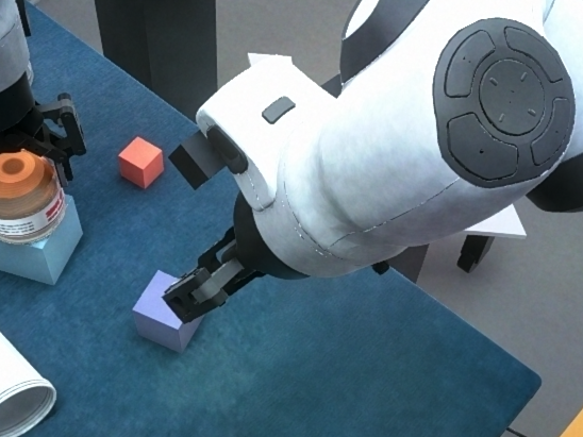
- The orange cube at (137, 154) — depth? (Unit: metres)
= 0.919
- distance from camera to the point at (469, 265)? (Unit: metres)
= 1.702
- I want the one farther from the camera, the point at (160, 275) or the point at (395, 111).
= point at (160, 275)
